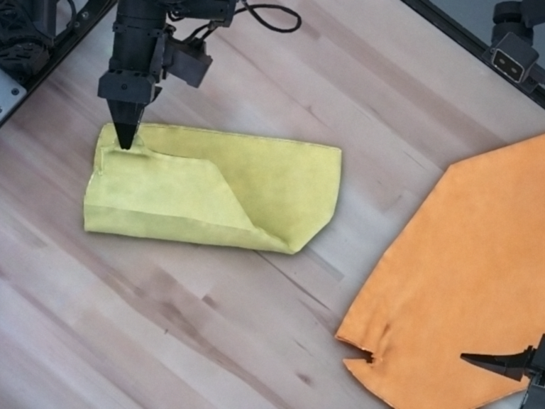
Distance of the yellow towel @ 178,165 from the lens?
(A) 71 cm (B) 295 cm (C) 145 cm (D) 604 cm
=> (B)
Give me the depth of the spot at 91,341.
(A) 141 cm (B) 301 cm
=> (B)
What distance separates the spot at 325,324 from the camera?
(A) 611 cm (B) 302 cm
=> (B)
